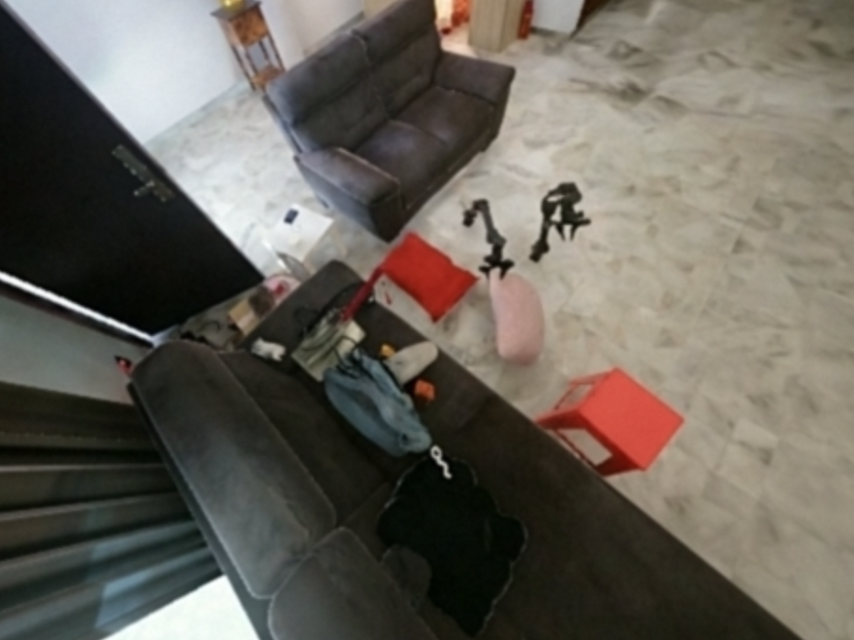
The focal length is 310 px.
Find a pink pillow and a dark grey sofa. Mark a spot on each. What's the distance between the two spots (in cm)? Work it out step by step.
Pink pillow: at (511, 304), depth ≈ 156.3 cm
Dark grey sofa: at (351, 117), depth ≈ 203.4 cm
Offset across the image ≈ 145.5 cm
Depth offset = 203.4 − 156.3 = 47.1 cm
Straight-line distance = √(offset across the image² + depth offset²) = √(145.5² + 47.1²) = 152.9 cm
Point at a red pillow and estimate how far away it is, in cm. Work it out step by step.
Pixel: (434, 269)
Edge pixels: (407, 293), (444, 255)
Size in the image = √((444 − 407)² + (293 − 255)²) = 53 px
True size ≈ 34.8 cm
Distance from the camera = focal length × true size / size in the image = 310 × 34.8 / 53 = 203.5 cm
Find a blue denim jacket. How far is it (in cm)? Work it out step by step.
Pixel: (408, 430)
Edge pixels: (350, 370), (411, 450)
Size in the image = √((411 − 350)² + (450 − 370)²) = 101 px
True size ≈ 34.2 cm
Distance from the camera = focal length × true size / size in the image = 310 × 34.2 / 101 = 105.0 cm
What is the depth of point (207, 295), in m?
2.059
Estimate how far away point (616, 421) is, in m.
1.101
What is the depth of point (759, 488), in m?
1.292
